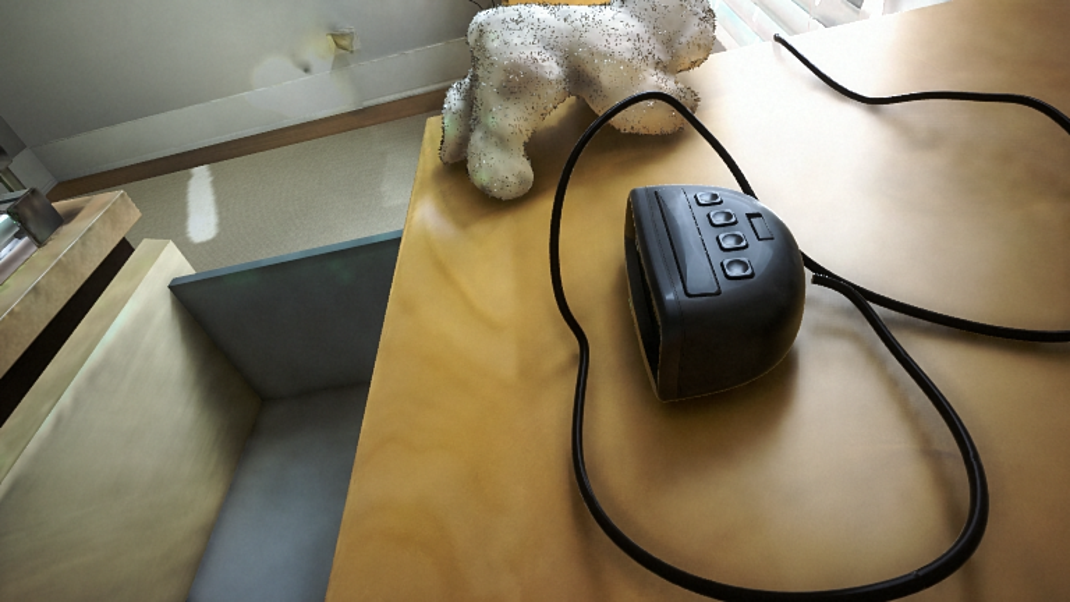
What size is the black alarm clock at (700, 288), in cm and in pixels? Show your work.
Physical size ≈ 7.0 cm
Edge pixels: (629, 296), (805, 278)
Size in the image = √((805 − 629)² + (296 − 278)²) = 177 px
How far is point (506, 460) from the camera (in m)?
0.228
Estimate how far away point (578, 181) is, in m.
0.360
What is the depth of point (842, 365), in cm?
22.7
